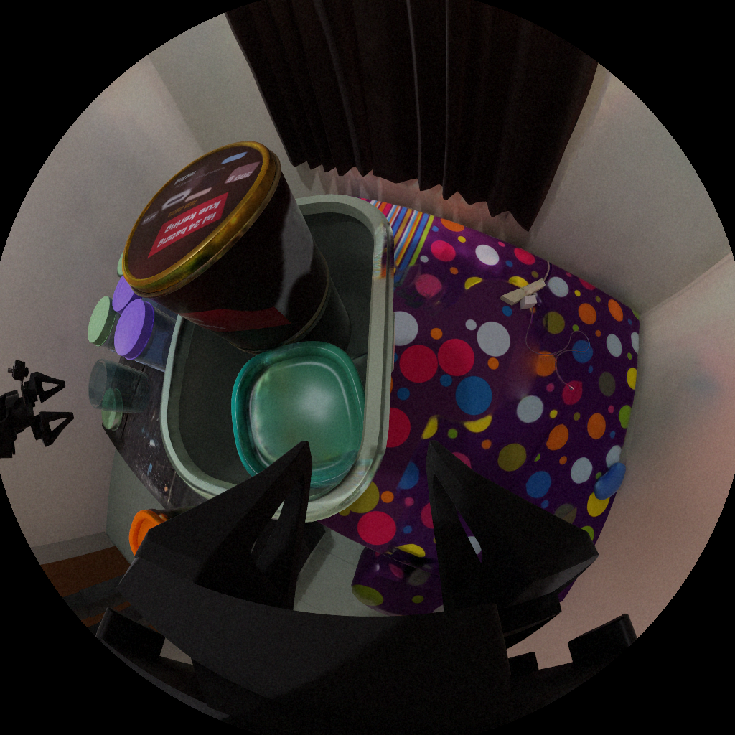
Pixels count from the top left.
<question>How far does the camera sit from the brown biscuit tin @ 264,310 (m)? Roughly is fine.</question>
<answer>0.17 m</answer>
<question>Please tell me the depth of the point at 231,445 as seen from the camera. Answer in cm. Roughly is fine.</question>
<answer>27 cm</answer>
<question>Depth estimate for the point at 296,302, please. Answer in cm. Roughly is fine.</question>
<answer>20 cm</answer>
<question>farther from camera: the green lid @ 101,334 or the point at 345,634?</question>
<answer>the green lid @ 101,334</answer>
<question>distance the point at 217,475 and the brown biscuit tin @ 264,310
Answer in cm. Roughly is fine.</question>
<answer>16 cm</answer>
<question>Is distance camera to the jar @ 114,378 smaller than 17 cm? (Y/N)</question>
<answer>N</answer>
